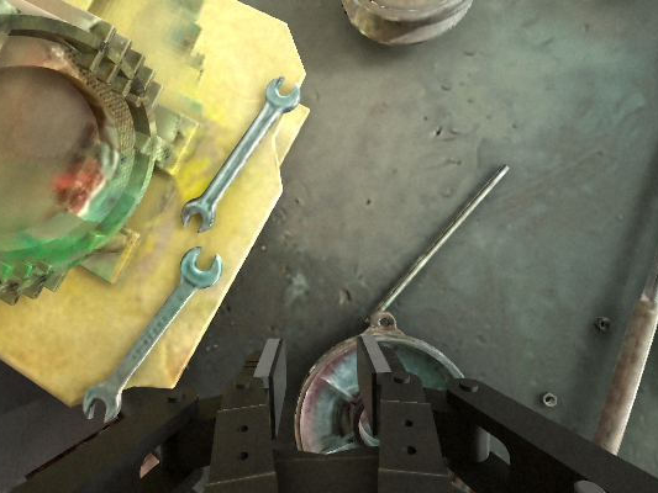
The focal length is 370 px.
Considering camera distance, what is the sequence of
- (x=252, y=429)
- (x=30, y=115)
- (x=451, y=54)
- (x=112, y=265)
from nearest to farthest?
(x=252, y=429) → (x=30, y=115) → (x=112, y=265) → (x=451, y=54)

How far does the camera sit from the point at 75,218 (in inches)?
6.96

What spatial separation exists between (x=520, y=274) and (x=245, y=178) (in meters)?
0.18

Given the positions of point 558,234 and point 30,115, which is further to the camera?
point 558,234

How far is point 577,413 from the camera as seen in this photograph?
0.762 feet

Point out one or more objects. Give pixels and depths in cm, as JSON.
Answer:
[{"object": "spanner", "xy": [206, 279], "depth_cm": 20.2}, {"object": "long steel bolt", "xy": [474, 200], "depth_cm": 23.9}, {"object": "long screwdriver", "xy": [633, 349], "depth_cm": 21.4}]

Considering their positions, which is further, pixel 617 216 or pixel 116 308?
pixel 617 216

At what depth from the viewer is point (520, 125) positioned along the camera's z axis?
245mm

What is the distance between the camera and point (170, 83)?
216mm

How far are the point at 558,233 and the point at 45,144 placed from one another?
11.19 inches

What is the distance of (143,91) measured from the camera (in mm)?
166

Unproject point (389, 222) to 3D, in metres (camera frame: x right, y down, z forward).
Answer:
(0.041, -0.016, 0.249)

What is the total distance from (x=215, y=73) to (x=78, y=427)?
0.50 metres

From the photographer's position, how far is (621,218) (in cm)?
23.6

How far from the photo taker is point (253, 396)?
0.10m

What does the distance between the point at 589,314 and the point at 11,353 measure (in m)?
0.36

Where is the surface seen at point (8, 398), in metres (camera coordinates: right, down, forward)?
(-0.298, 0.141, 0.329)

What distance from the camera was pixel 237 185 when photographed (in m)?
0.21
